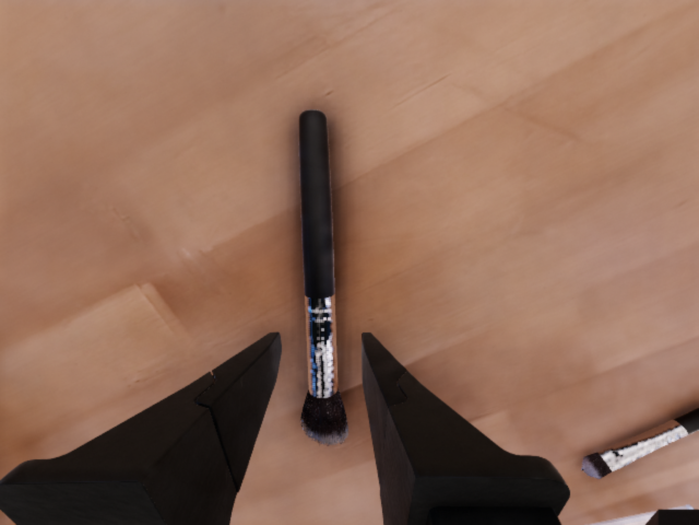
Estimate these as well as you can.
lens-to-thick black brush at (x=318, y=423) distance (cm): 13
3D dist the thick black brush at (x=318, y=423) to the point at (x=177, y=46) (cm): 16
the point at (x=414, y=403) distance to camera (cm): 7
the point at (x=43, y=329) z-depth (cm): 14
the point at (x=177, y=46) camera depth (cm): 11
the point at (x=414, y=403) to the point at (x=211, y=112) dist (cm): 12
